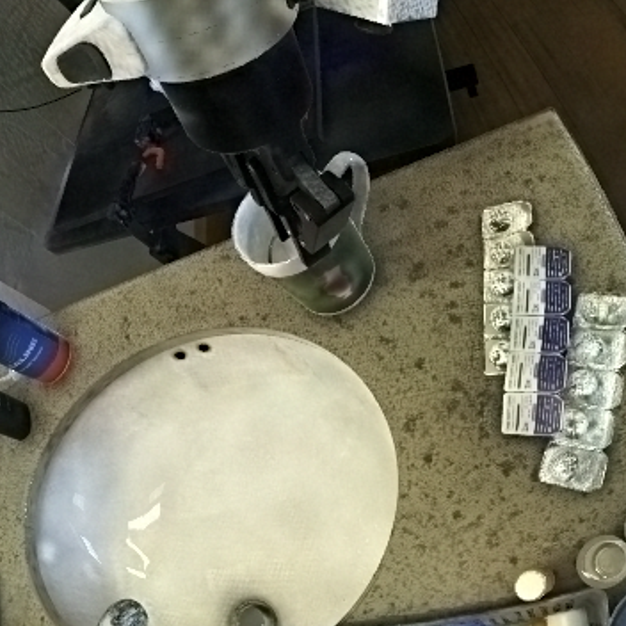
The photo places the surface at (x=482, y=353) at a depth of 441 mm.
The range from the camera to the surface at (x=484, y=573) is 369 mm.
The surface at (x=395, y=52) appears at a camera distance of 624 mm.
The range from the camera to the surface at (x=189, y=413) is 660 mm.
